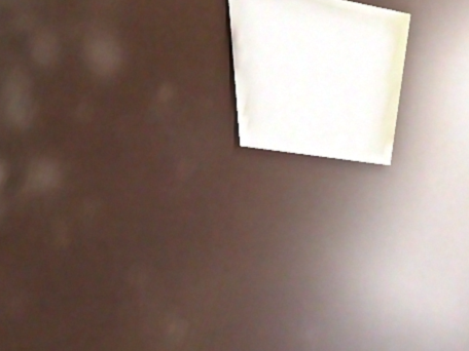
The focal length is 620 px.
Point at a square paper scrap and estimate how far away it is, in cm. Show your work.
Location: (327, 70)
Edge pixels: (233, 60), (401, 83)
Size in the image = √((401 − 233)² + (83 − 60)²) = 170 px
Actual size ≈ 6.4 cm
Distance from the camera = focal length × actual size / size in the image = 620 × 6.4 / 170 = 23.3 cm
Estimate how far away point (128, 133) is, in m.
0.236
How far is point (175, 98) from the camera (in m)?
0.236
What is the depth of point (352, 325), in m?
0.240
